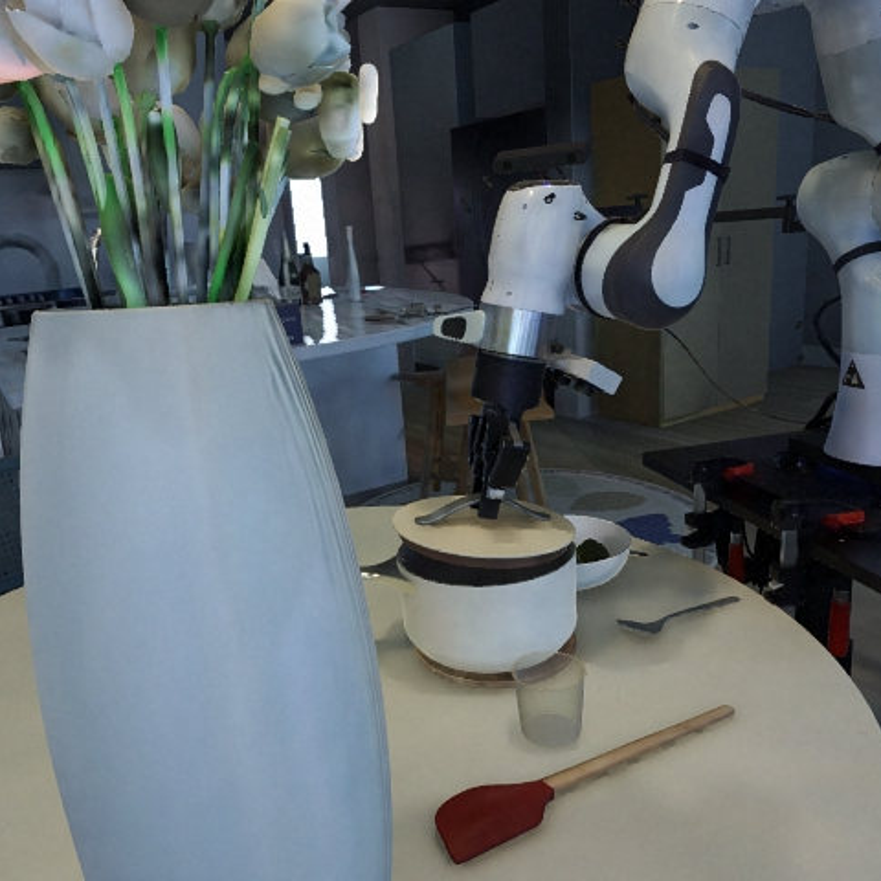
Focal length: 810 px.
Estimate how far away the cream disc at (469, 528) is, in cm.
87.2
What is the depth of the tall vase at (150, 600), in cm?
40.6
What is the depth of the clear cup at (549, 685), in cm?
75.0
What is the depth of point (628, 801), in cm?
67.1
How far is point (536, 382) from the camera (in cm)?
83.8
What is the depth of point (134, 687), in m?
0.385
